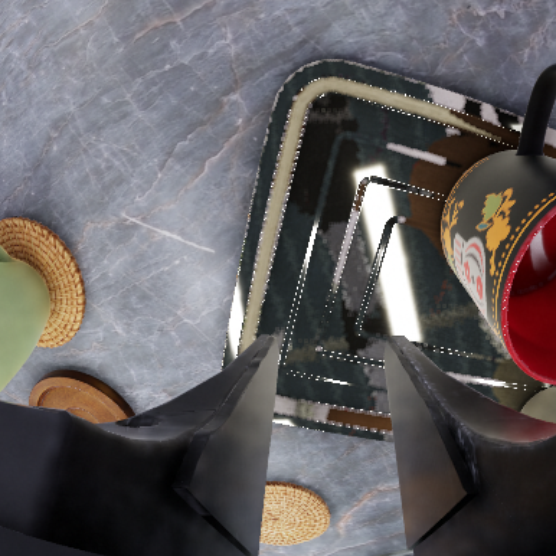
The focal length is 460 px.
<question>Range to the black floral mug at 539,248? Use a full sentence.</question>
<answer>The black floral mug at 539,248 sits 266 millimeters from the camera.</answer>
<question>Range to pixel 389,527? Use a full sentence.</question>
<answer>Pixel 389,527 sits 401 millimeters from the camera.</answer>
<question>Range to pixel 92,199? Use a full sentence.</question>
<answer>Pixel 92,199 sits 296 millimeters from the camera.</answer>
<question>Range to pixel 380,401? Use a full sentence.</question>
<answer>Pixel 380,401 sits 336 millimeters from the camera.</answer>
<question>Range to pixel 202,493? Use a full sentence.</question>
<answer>Pixel 202,493 sits 65 millimeters from the camera.</answer>
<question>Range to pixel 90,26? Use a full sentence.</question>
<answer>Pixel 90,26 sits 251 millimeters from the camera.</answer>
